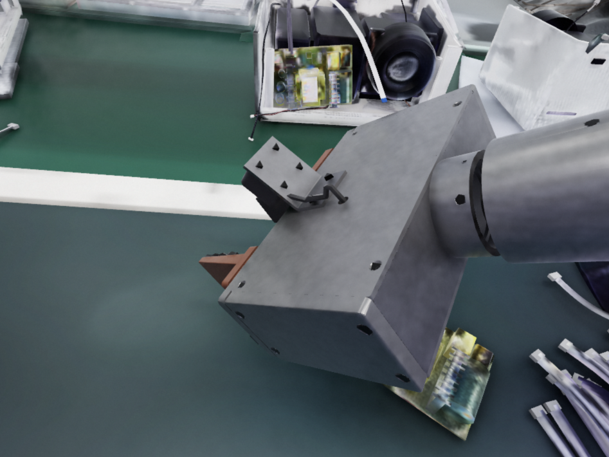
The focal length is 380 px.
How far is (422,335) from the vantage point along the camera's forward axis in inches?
5.16

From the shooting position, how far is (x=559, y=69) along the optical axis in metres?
0.44

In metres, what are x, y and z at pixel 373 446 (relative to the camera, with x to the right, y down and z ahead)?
(0.044, 0.137, 0.237)

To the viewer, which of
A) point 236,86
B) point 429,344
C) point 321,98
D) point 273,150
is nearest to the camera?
point 429,344

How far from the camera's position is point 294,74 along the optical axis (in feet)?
1.52

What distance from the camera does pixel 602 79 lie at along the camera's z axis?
0.45 metres

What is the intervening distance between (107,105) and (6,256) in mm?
246

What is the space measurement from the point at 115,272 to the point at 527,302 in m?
0.35

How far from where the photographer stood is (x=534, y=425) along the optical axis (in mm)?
255

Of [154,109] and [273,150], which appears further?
[154,109]

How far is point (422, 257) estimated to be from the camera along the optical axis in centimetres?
13.6

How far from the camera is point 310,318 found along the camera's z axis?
13.0cm

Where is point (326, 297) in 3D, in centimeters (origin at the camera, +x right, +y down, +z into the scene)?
(0.7, 2.3, 12.5)

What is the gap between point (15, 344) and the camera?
261 mm

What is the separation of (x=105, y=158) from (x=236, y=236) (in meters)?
0.18

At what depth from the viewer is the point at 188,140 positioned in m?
0.44

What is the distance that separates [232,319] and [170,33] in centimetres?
57.4

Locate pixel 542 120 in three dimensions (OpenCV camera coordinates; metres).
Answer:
(0.315, -0.143, 0.496)

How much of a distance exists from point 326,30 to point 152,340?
39.4 centimetres

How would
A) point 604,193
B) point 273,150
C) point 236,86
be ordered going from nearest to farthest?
point 604,193
point 273,150
point 236,86

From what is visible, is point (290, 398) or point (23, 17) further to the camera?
point (23, 17)

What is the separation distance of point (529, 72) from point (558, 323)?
0.35 metres

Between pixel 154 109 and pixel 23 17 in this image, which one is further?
pixel 23 17
